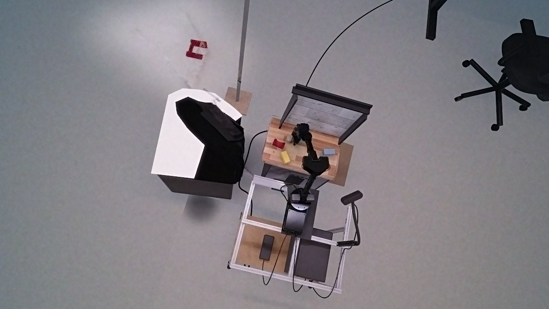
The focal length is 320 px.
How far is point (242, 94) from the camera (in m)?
2.323
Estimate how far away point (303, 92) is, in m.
1.389
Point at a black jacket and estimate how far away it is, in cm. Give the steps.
Position in the image: (192, 115)
Edge pixels: (189, 96), (244, 162)
Apparent size = sqrt((244 - 189)**2 + (162 - 96)**2) = 86 px
True size ~ 47.1 cm
Depth = focal length * true size / apparent size = 320 * 47.1 / 86 = 175.3 cm
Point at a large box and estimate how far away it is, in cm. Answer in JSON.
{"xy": [196, 168], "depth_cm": 163.8}
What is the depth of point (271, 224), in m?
1.928
